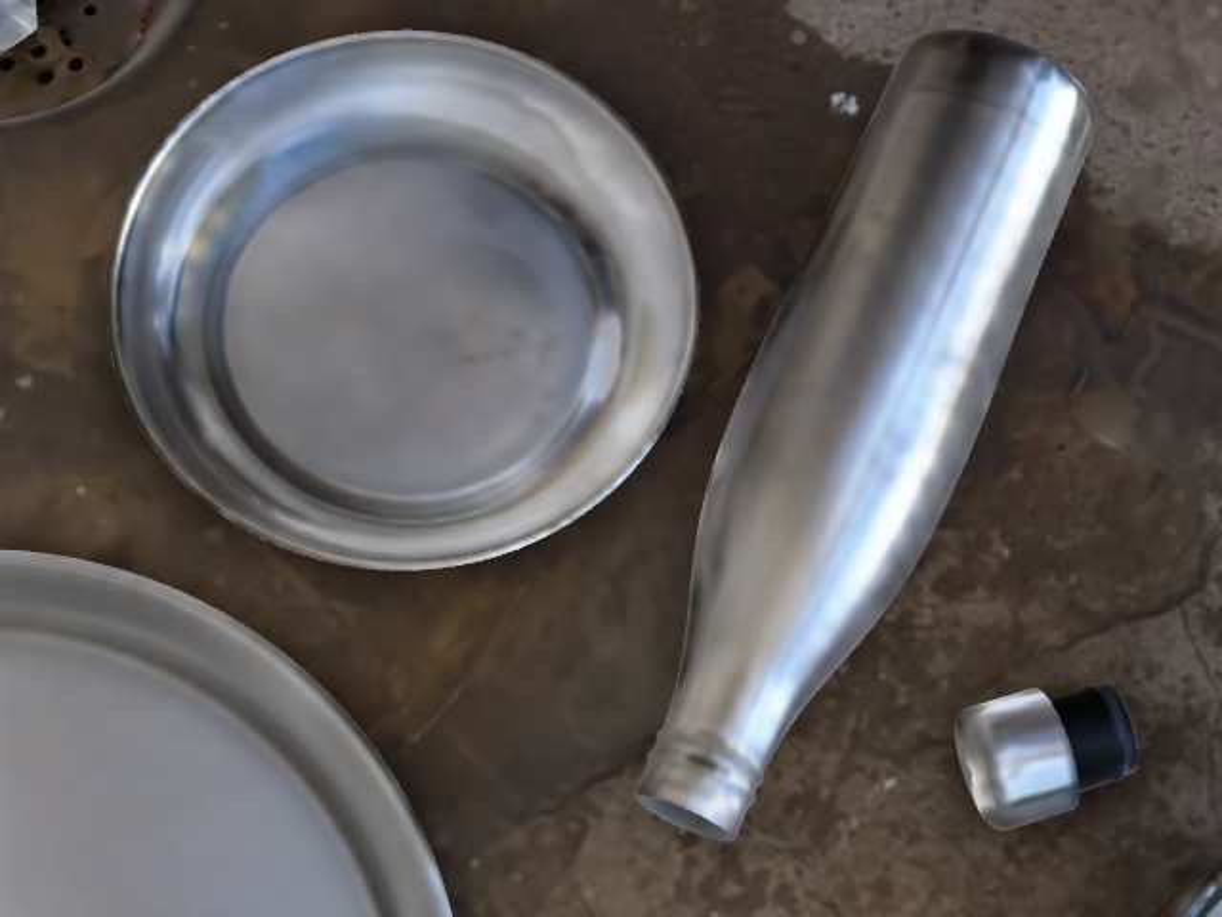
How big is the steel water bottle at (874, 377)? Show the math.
True size: about 25.2 cm
Endpoints: (676, 825), (1023, 44)
Size in the image = sqrt((1023 - 676)^2 + (825 - 44)^2) = 855 px
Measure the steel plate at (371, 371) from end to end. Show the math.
True size: about 17.9 cm
Endpoints: (105, 300), (700, 300)
Size in the image = 700 - 105 = 595 px
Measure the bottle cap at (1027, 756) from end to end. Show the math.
True size: about 5.1 cm
Endpoints: (964, 776), (1132, 724)
Size in the image = sqrt((1132 - 964)^2 + (776 - 724)^2) = 176 px
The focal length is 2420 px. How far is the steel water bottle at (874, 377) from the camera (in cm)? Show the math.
Depth = focal length * true size / size in the image = 2420 * 25.2 / 855 = 71.3 cm
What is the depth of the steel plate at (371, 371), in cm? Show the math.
Depth = focal length * true size / size in the image = 2420 * 17.9 / 595 = 72.8 cm
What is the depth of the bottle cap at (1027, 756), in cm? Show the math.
Depth = focal length * true size / size in the image = 2420 * 5.1 / 176 = 70.1 cm
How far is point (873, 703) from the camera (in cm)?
72.5
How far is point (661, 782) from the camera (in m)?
0.67
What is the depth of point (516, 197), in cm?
77.4
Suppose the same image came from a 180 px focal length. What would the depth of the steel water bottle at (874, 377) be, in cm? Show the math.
Depth = focal length * true size / size in the image = 180 * 25.2 / 855 = 5.3 cm
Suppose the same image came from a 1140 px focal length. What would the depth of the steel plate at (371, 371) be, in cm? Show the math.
Depth = focal length * true size / size in the image = 1140 * 17.9 / 595 = 34.3 cm
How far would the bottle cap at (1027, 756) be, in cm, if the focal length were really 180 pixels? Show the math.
Depth = focal length * true size / size in the image = 180 * 5.1 / 176 = 5.2 cm
